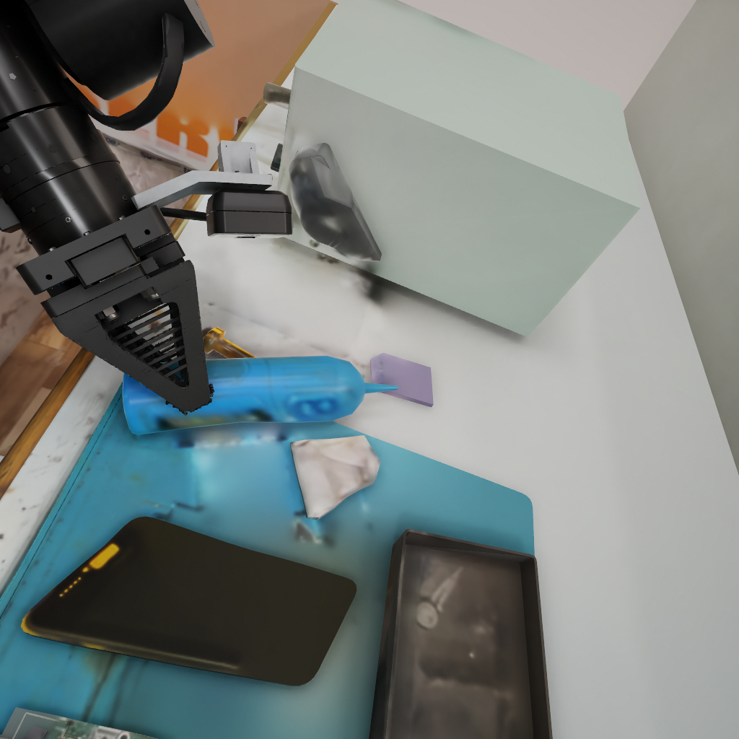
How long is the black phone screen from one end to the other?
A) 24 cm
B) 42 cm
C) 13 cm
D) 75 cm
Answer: C) 13 cm
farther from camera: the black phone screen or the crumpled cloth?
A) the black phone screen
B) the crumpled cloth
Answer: B) the crumpled cloth
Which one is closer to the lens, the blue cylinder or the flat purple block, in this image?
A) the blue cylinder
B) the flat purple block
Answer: A) the blue cylinder
